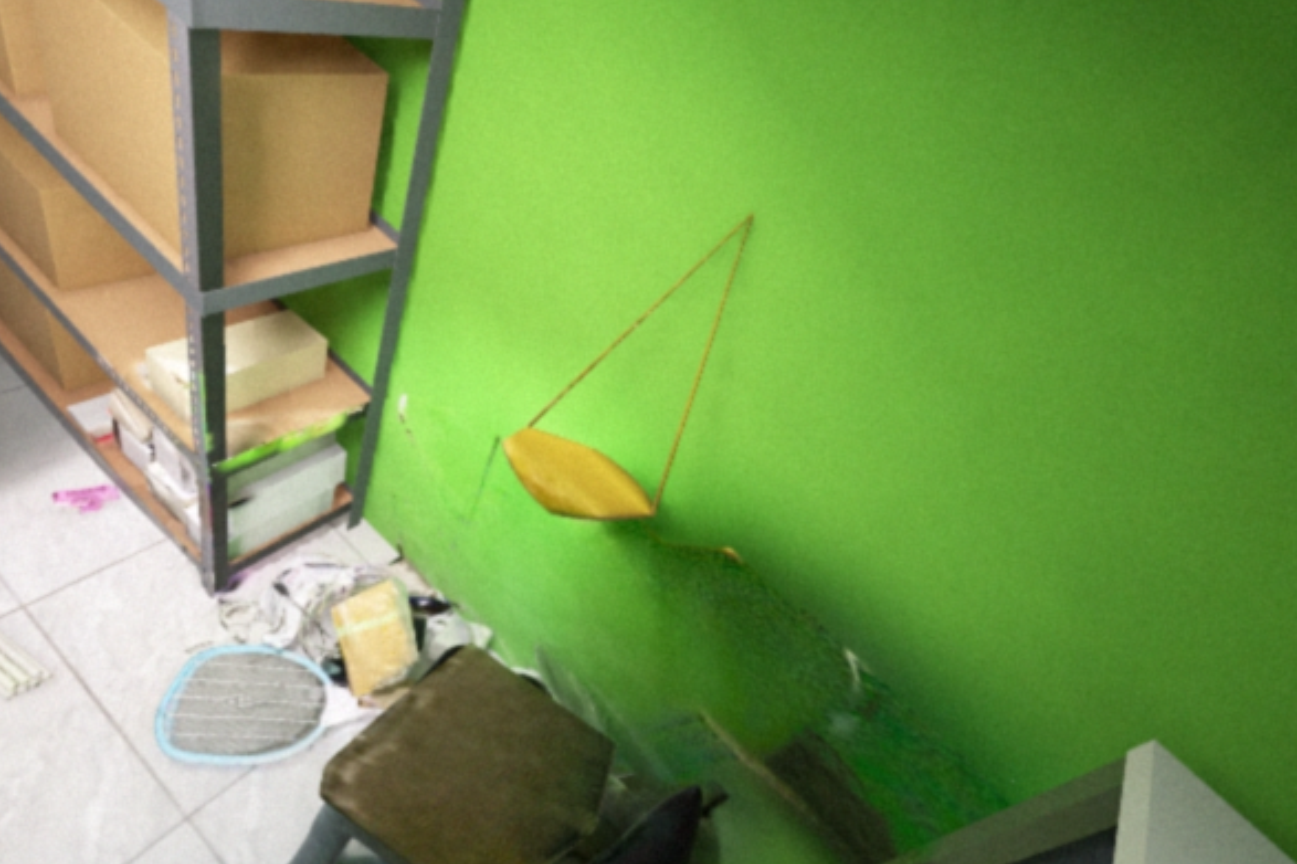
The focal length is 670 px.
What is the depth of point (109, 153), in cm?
89.6
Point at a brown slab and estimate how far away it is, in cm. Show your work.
Location: (471, 825)
Opposite edges: (384, 711), (571, 847)
Size in the image = √((571 − 384)² + (847 − 711)²) = 231 px
True size ≈ 30.4 cm
Depth = focal length × true size ÷ size in the image = 670 × 30.4 ÷ 231 = 88.2 cm
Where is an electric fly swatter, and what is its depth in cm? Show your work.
Location: (244, 690)
Opposite edges: (269, 648), (269, 762)
Size in the image = 762 − 648 = 114 px
True size ≈ 20.5 cm
Depth = focal length × true size ÷ size in the image = 670 × 20.5 ÷ 114 = 120.5 cm
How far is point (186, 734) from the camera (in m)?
1.155
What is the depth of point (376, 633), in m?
1.299
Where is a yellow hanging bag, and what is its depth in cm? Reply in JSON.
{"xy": [586, 493], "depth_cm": 91.7}
